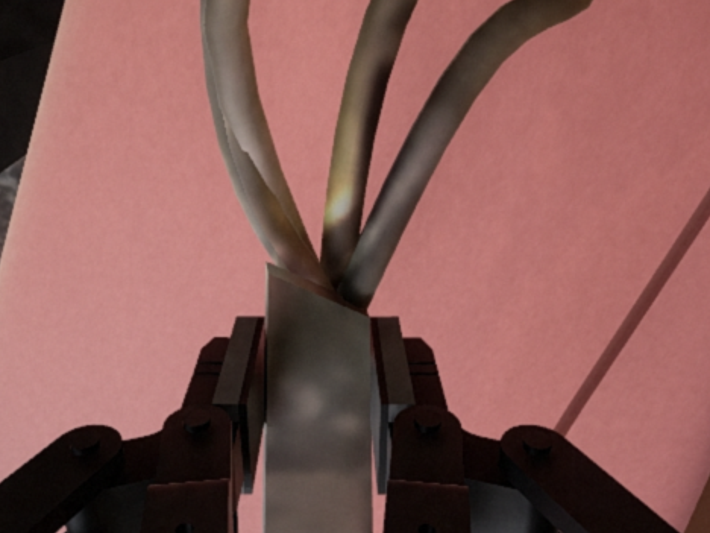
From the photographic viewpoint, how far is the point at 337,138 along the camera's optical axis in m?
0.136

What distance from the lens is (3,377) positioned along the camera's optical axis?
255mm

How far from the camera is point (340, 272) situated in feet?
0.496

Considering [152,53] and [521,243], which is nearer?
[152,53]

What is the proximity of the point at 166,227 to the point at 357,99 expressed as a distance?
0.119 meters

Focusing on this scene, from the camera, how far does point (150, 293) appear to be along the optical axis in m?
0.241

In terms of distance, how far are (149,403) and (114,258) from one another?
0.057 meters

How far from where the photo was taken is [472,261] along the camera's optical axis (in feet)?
0.772

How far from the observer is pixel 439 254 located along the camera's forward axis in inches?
9.23

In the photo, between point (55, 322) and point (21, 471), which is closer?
point (21, 471)

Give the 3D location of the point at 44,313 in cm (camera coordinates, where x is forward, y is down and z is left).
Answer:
(24.4, 1.6, 10.7)

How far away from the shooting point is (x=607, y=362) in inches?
10.00

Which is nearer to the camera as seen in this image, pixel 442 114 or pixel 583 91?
pixel 442 114

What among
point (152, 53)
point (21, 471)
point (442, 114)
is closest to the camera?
point (21, 471)

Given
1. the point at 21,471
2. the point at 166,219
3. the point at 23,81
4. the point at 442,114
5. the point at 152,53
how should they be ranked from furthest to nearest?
the point at 23,81
the point at 166,219
the point at 152,53
the point at 442,114
the point at 21,471

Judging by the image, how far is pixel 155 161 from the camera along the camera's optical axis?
0.222 meters

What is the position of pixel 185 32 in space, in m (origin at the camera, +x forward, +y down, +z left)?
(0.206, -0.067, 0.049)

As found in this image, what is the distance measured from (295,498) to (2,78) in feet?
1.881

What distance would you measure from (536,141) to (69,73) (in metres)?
0.141

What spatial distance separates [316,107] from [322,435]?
0.100 m

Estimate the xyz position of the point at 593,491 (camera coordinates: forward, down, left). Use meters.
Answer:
(0.114, 0.035, -0.037)

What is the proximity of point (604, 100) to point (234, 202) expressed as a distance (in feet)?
0.381

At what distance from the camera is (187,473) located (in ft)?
0.379
